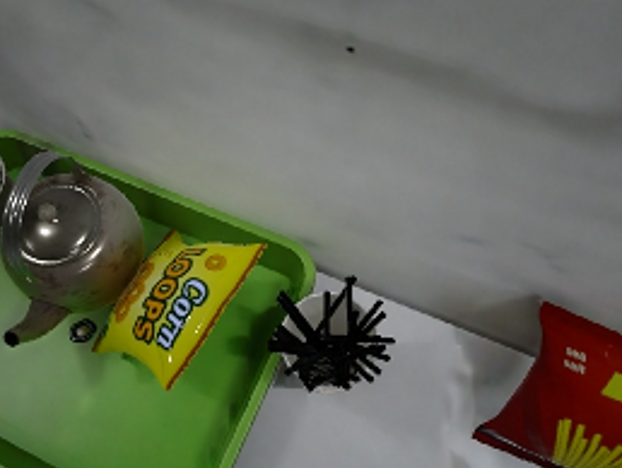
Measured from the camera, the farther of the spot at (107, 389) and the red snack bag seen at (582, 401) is the spot at (107, 389).
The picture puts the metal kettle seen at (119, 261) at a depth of 492 millimetres.
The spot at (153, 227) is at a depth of 580 millimetres.
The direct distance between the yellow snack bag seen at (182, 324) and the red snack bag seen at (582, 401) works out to 287 millimetres.
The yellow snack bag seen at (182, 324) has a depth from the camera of 450 millimetres.
